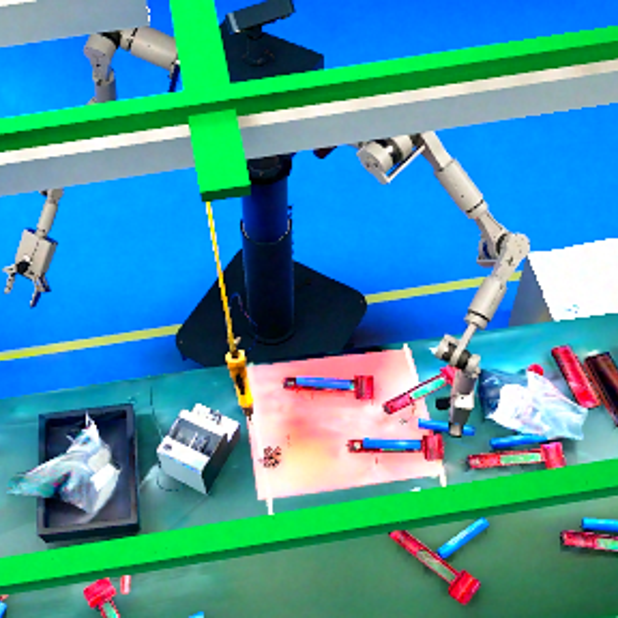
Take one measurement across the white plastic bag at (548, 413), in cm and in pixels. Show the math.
True span ≈ 21.1 cm
Opposite edges: (502, 390), (581, 430)
Span in the image = √((581 - 502)² + (430 - 390)²) = 89 px
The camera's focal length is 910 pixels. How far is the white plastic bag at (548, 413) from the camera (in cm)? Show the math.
Distance = focal length · true span / span in the image = 910 · 21.1 / 89 = 215.7 cm
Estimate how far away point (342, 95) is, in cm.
113.6
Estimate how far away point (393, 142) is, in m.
1.960
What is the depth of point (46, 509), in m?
2.219
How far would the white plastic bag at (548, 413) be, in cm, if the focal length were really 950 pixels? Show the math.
Distance = focal length · true span / span in the image = 950 · 21.1 / 89 = 225.2 cm
